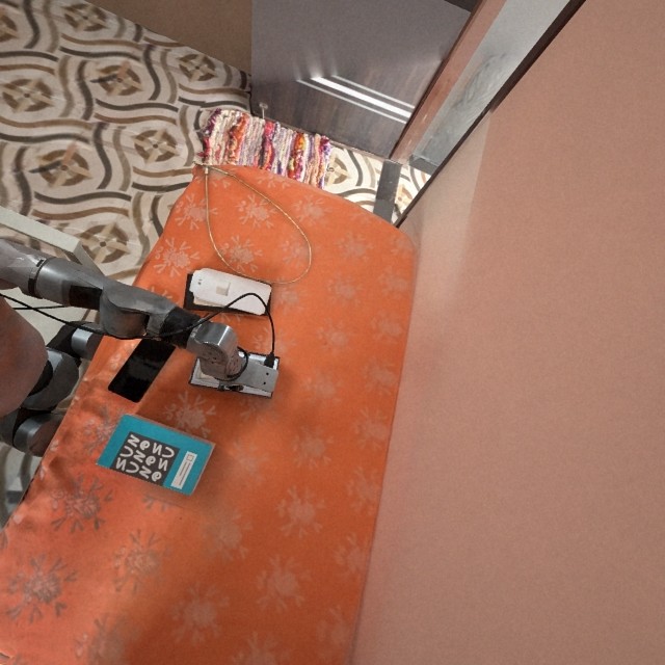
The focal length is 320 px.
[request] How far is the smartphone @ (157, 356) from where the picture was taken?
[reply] By my estimate, the smartphone @ (157, 356) is 722 mm from the camera.
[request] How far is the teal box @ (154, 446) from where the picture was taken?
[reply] By my estimate, the teal box @ (154, 446) is 632 mm from the camera.
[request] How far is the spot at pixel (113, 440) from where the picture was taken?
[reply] By my estimate, the spot at pixel (113, 440) is 617 mm from the camera.
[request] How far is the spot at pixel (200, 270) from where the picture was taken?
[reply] By my estimate, the spot at pixel (200, 270) is 783 mm from the camera.
